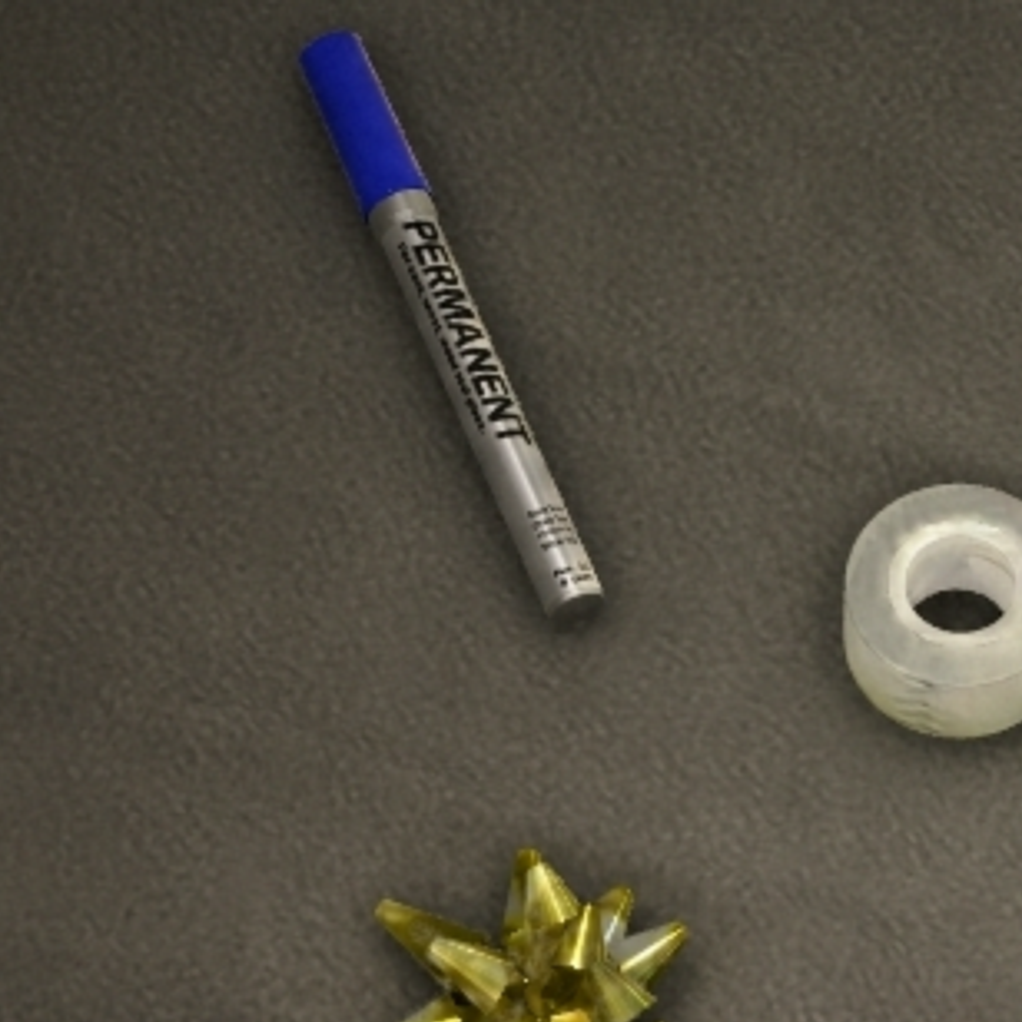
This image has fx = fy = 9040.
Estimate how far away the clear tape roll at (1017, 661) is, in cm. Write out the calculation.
Actual size ~ 5.9 cm
Edge pixels: (958, 484), (958, 735)
Apparent size = 735 - 484 = 251 px
Depth = focal length * actual size / apparent size = 9040 * 5.9 / 251 = 212.5 cm
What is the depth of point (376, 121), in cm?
215.6
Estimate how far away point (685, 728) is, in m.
2.108
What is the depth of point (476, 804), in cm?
209.5
